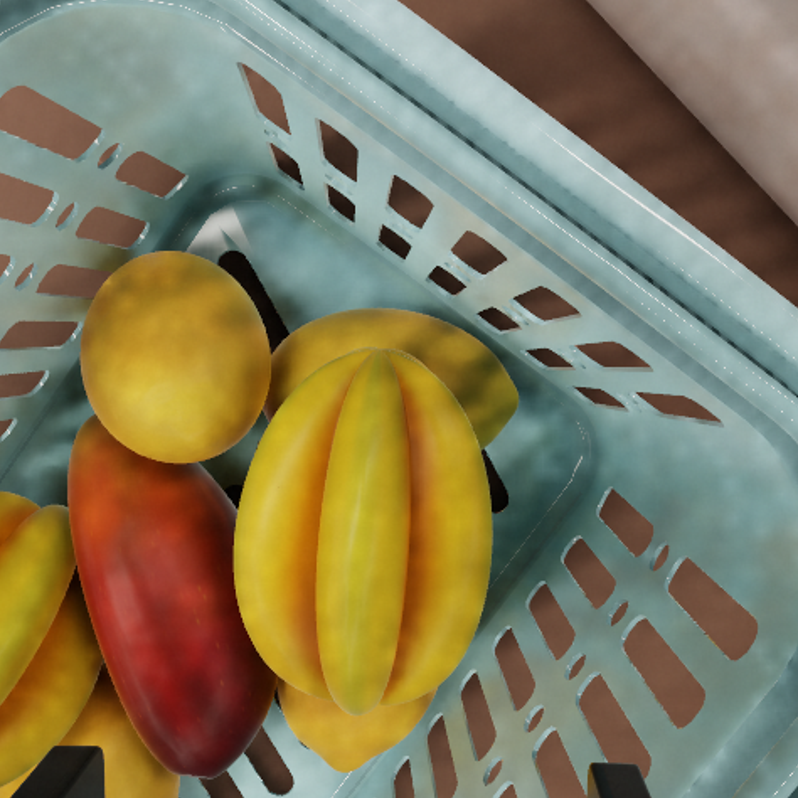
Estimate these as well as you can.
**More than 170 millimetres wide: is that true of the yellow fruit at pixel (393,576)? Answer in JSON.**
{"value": false}

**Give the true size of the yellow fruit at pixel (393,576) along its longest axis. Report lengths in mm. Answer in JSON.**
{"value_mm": 100}

